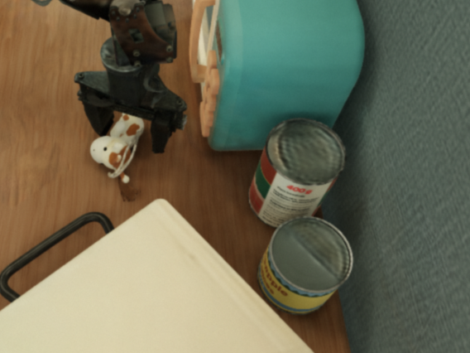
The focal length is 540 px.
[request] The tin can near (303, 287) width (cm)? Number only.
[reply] 6.0
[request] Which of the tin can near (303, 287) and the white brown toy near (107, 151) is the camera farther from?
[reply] white brown toy
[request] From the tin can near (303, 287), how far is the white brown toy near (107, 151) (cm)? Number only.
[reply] 20.6
